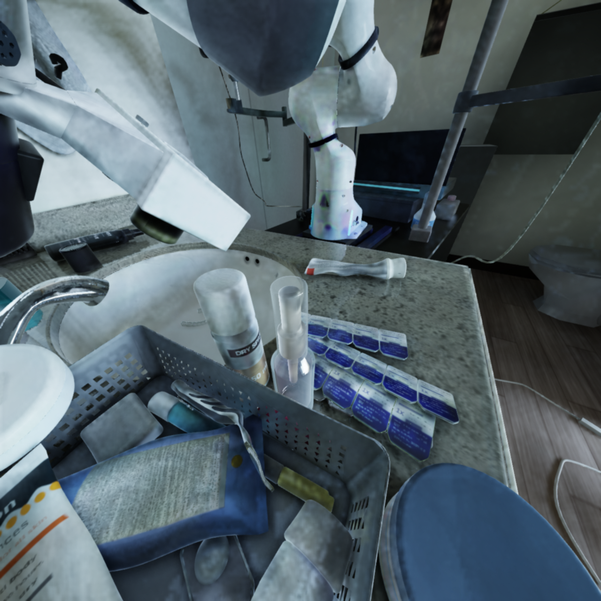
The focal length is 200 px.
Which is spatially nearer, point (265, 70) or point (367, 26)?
point (265, 70)

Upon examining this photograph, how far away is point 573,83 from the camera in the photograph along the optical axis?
38.4 centimetres

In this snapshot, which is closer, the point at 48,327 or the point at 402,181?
the point at 48,327

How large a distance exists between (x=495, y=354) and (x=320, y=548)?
5.152 feet

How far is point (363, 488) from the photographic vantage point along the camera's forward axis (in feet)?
0.403

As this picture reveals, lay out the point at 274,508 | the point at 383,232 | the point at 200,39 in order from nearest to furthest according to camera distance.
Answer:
the point at 200,39, the point at 274,508, the point at 383,232

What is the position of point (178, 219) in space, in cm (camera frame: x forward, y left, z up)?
(7.6, 4.5, 3.0)

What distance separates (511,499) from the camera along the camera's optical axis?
0.325 feet

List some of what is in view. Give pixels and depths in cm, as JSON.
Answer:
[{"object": "blue white packets", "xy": [336, 327], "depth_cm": 25.2}]

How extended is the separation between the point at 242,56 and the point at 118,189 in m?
0.724

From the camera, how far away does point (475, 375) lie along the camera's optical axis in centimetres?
20.6

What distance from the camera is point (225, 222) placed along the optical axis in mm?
88

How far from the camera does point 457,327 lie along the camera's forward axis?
258mm

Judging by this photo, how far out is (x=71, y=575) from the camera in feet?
0.285

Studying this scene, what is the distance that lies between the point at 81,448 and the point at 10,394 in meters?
0.080

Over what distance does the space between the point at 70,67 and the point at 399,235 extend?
0.952 m

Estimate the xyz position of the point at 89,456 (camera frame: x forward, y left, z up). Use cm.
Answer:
(16.1, 16.5, -12.2)

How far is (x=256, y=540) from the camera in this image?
124mm
